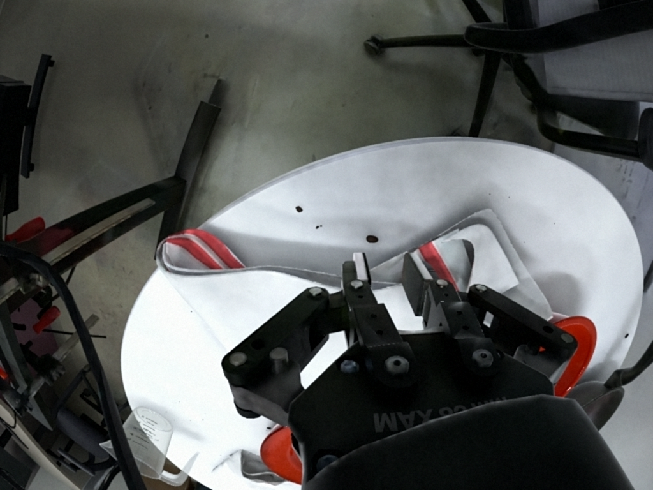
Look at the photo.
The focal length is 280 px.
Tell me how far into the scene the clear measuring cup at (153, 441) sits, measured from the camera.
10.3 inches.
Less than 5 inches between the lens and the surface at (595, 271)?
No.
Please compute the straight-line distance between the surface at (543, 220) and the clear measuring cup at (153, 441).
20.1 inches.
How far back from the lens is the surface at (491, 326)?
4.4 inches.
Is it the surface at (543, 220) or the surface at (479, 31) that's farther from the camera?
The surface at (479, 31).
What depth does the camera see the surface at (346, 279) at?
5.6 inches.
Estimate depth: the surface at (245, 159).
35.1 inches.
